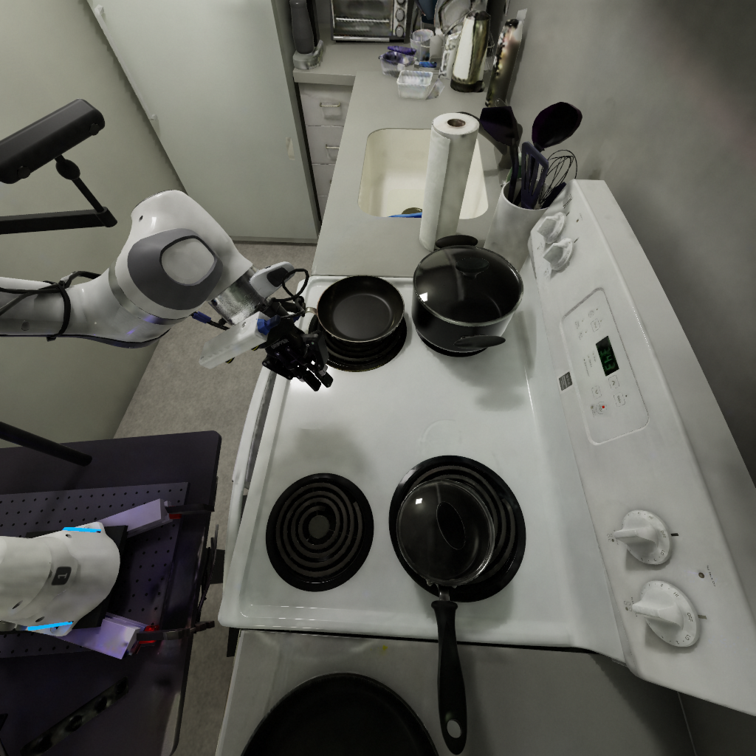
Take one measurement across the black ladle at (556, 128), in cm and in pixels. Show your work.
Actual span ≈ 7.4 cm
Edges: (544, 109), (564, 140)
Span in the image = √((564 - 544)² + (140 - 109)²) = 37 px
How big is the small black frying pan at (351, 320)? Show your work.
Actual span ≈ 19.9 cm
Edges: (327, 331), (394, 286)
Span in the image = √((394 - 327)² + (331 - 286)²) = 81 px
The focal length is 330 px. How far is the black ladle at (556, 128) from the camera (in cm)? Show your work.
Distance = focal length × actual span / span in the image = 330 × 7.4 / 37 = 66.0 cm
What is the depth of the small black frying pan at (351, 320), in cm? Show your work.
Distance = focal length × actual span / span in the image = 330 × 19.9 / 81 = 81.1 cm
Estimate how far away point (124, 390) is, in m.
1.702
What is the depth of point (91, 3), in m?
1.335
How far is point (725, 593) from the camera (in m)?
0.311
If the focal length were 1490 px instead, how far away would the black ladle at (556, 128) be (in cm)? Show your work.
Distance = focal length × actual span / span in the image = 1490 × 7.4 / 37 = 298.0 cm
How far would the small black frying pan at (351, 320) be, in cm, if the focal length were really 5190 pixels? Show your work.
Distance = focal length × actual span / span in the image = 5190 × 19.9 / 81 = 1275.1 cm
